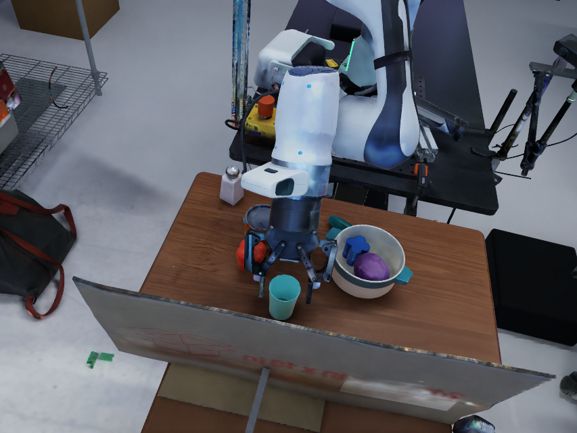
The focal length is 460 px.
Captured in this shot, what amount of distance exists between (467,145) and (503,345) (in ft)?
2.840

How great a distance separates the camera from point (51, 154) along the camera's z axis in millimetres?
2002

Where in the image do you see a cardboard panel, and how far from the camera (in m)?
(235,358), 0.710 m

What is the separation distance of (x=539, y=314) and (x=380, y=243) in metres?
1.035

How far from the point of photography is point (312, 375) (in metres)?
0.708

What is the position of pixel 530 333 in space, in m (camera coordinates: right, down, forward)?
(0.868, 0.418, 1.634)

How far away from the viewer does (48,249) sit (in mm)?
1598

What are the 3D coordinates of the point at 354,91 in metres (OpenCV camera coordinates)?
(0.176, -0.331, 1.217)

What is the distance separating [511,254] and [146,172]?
151.2cm

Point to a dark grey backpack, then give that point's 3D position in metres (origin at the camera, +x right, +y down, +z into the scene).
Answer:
[17,249], at (-0.873, 0.108, 1.498)

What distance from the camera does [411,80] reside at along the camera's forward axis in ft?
2.113

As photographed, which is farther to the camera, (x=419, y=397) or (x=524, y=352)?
(x=524, y=352)

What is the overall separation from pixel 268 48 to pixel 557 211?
66.80 inches

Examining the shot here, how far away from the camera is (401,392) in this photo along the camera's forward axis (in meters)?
0.705

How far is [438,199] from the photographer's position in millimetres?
985

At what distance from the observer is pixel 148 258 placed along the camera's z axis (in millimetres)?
1694

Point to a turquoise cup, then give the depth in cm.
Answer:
(283, 293), 75.3 cm

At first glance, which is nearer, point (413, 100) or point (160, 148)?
point (413, 100)

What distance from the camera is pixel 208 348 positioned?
0.688m

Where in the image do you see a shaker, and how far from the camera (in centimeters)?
(231, 186), 86.6 centimeters

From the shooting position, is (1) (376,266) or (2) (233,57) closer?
(1) (376,266)
